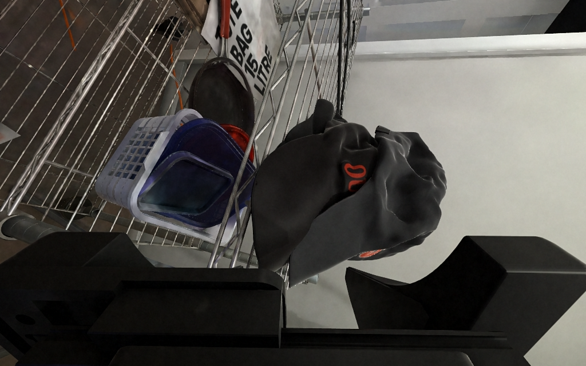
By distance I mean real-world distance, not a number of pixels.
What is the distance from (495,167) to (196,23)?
38.34 inches

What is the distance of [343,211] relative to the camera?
8.21 inches

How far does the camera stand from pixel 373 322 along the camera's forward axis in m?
0.10

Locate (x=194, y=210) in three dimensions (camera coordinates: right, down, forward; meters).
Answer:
(-0.199, 0.056, 0.435)

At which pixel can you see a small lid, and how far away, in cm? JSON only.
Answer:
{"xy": [191, 184], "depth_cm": 37.4}

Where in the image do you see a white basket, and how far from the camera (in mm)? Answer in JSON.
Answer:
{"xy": [119, 193], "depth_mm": 304}

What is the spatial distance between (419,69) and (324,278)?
902 millimetres

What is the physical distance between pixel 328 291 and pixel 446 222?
481 mm

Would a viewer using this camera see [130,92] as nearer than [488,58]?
No

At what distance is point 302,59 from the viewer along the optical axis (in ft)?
3.27

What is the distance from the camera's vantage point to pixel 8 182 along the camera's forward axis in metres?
0.69

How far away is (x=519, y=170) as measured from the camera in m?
0.71

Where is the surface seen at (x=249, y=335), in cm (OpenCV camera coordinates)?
(-0.7, 2.3, 3.2)

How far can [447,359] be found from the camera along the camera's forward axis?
28 mm

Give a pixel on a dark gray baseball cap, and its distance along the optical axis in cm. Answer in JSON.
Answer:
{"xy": [375, 214], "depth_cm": 21.4}

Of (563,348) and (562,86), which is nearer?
(563,348)

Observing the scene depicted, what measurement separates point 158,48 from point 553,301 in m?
1.49

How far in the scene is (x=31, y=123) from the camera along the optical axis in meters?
0.72

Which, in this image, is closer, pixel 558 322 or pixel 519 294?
pixel 519 294

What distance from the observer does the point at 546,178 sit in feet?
2.25
